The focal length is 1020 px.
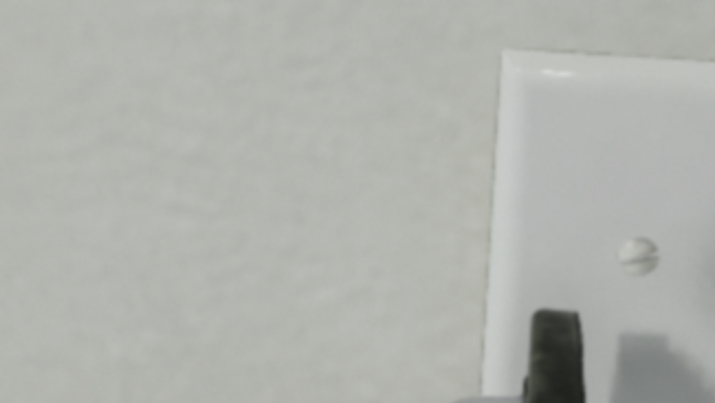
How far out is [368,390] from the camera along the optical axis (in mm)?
203

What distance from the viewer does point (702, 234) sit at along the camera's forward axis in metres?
0.176

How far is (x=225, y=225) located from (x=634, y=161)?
0.078m

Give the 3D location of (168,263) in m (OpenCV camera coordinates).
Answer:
(-0.036, 0.012, 0.203)

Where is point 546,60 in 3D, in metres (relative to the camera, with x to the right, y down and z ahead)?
(0.033, -0.024, 0.175)

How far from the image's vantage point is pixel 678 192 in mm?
175

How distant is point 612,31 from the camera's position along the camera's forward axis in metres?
0.174

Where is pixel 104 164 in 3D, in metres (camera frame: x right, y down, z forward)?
(-0.047, -0.007, 0.199)

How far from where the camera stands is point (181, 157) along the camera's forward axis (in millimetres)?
196

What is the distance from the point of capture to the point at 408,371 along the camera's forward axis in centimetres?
20.1

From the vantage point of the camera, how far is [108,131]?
7.74 inches

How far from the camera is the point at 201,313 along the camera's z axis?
0.672 feet

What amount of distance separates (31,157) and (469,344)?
0.296 feet

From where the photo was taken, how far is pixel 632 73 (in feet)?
0.564
